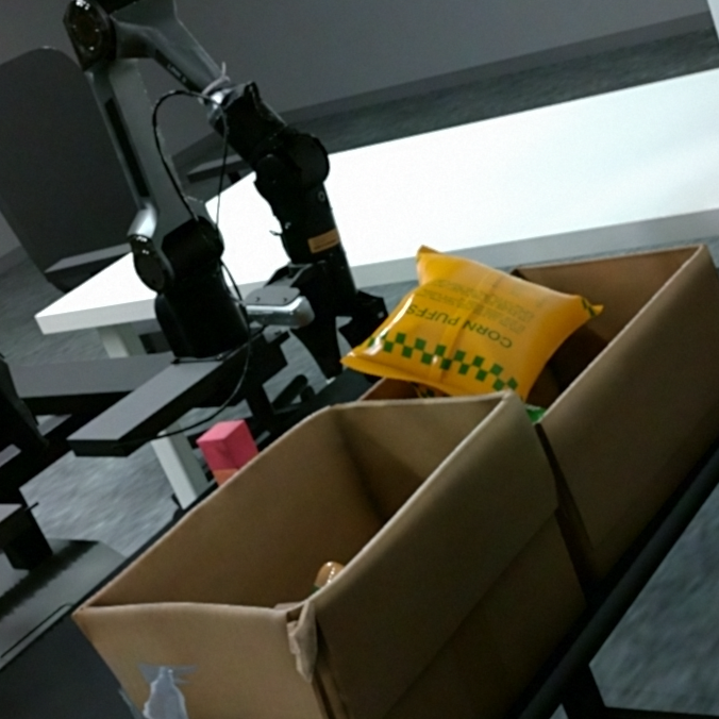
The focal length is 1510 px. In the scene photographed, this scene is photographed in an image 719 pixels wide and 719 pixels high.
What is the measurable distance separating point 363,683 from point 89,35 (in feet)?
2.882

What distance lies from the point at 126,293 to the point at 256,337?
68.8 cm

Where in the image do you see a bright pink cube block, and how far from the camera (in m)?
(236, 441), 1.460 m

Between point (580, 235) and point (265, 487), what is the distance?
78.7cm

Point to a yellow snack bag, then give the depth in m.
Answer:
[438, 339], 1.196 m

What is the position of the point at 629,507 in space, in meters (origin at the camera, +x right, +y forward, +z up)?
(0.211, 1.173, -0.116)

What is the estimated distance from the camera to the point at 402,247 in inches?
79.38

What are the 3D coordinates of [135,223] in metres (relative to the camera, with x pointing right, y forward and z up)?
(-0.250, 1.695, 0.151)

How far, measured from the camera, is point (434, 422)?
112.5 cm

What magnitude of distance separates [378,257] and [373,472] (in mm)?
858

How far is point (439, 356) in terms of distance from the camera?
1.194m

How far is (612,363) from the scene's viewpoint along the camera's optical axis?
3.808 ft

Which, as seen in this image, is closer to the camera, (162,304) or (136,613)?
(136,613)

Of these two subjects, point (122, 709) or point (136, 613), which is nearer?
point (136, 613)

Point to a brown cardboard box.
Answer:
(451, 621)

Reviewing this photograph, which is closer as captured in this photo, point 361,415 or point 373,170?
point 361,415

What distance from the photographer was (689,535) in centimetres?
265.5

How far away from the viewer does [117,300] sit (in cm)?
236.0

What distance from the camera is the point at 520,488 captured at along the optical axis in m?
1.052

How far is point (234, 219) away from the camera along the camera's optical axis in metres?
2.572
